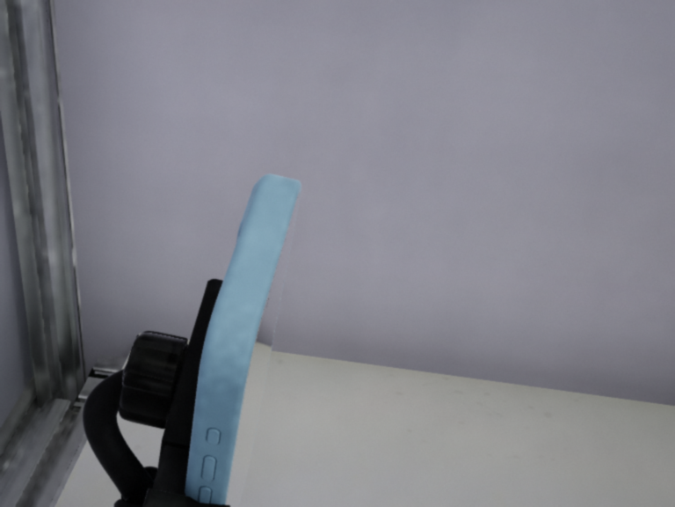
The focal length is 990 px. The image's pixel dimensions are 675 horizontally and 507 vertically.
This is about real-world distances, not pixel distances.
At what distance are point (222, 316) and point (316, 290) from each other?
0.395 meters

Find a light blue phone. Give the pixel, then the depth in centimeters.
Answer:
(211, 480), 26.3 centimeters

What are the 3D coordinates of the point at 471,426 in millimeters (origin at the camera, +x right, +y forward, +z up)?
(83, 612, -107)

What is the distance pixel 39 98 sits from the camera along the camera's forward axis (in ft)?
1.836

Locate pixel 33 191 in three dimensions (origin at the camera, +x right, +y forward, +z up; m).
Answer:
(-0.185, 0.601, 0.038)

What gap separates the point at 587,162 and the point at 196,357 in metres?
0.338

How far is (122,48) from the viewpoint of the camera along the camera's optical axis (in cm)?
56.3

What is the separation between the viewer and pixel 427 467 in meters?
0.577

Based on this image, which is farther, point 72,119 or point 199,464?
point 72,119

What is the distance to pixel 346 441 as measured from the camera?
1.934 feet

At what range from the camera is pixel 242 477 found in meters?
0.340

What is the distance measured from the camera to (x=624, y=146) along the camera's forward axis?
562mm

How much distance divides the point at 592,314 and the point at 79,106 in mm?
339

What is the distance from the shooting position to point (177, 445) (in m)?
0.282

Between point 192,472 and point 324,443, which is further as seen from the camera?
point 324,443

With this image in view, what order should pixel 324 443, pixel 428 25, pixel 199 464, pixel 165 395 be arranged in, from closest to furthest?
pixel 199 464
pixel 165 395
pixel 428 25
pixel 324 443

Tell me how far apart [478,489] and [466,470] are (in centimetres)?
1.6

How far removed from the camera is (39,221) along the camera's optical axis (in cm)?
61.2
